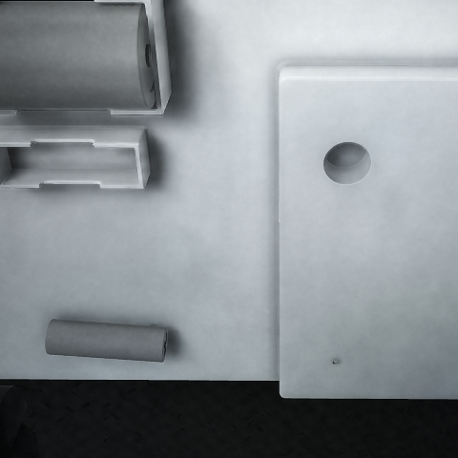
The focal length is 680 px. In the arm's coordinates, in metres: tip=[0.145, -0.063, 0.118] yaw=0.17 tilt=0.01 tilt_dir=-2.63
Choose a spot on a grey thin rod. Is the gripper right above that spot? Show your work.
Grey thin rod: pixel (110, 339)
Going straight down, the gripper lands at: (306, 25)
Offset right in the image ≈ -0.082 m
Offset up in the image ≈ -0.129 m
Image right, in the arm's axes = (cos(yaw), sin(yaw)) = (cos(0.17), sin(0.17)) = (0.986, 0.169)
Image up, in the arm's axes = (-sin(yaw), cos(yaw)) = (-0.169, 0.986)
Move = offset right × image right + offset up × image up = -0.082 × (0.986, 0.169) + (-0.129) × (-0.169, 0.986) = (-0.059, -0.141) m
New position = tip + move = (0.145, -0.063) + (-0.059, -0.141) = (0.086, -0.204) m
Distance to move = √((-0.059)² + (-0.141)²) = 0.153 m
Lined up (within 0.02 m)? 0.153 ≥ 0.02, so no
